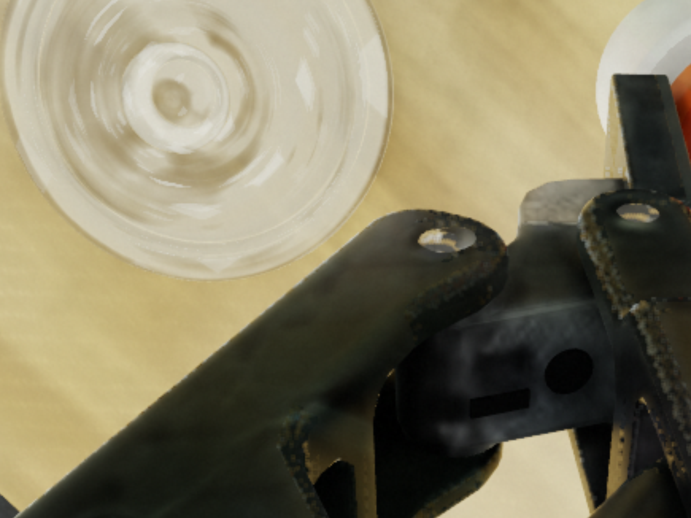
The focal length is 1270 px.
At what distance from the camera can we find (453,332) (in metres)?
0.119

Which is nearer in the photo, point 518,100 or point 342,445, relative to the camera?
point 342,445

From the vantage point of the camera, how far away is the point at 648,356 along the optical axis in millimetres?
97

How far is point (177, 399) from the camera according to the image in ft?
0.330

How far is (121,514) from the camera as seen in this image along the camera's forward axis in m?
0.089

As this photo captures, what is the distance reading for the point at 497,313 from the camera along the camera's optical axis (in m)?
0.119

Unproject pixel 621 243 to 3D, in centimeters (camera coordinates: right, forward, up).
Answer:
(2.6, 11.7, 0.1)

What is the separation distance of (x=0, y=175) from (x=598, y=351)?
0.251 metres

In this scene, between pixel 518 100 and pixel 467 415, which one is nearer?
pixel 467 415

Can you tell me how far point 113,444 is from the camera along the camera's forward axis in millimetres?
96

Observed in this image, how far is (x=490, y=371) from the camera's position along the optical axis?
0.122 m

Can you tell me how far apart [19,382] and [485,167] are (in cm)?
14.2

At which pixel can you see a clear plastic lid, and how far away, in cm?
[124,70], 31.9 cm

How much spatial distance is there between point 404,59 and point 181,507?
240mm

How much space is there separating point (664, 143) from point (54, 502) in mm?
82

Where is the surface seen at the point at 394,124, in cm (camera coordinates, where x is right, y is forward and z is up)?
(1.3, 32.3, 3.4)

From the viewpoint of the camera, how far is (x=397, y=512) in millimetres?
122
